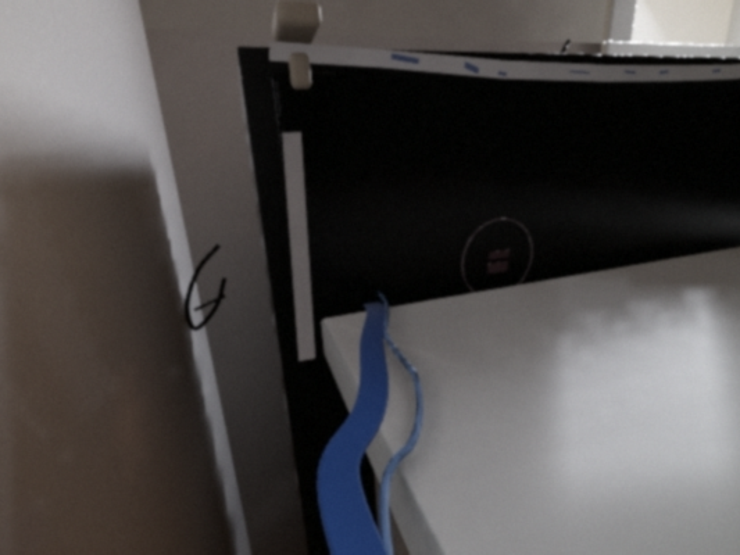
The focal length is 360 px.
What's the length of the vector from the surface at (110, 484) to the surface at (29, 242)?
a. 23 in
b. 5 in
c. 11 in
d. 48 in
b
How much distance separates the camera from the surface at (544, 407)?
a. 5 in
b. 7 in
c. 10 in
a
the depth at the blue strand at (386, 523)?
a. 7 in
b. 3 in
b
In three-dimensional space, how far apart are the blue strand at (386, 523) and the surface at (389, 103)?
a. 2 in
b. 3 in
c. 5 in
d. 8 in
d
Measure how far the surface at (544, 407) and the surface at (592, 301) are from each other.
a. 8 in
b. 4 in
b
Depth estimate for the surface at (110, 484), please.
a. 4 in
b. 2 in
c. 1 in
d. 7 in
d
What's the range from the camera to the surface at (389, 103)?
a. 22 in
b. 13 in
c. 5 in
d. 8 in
d
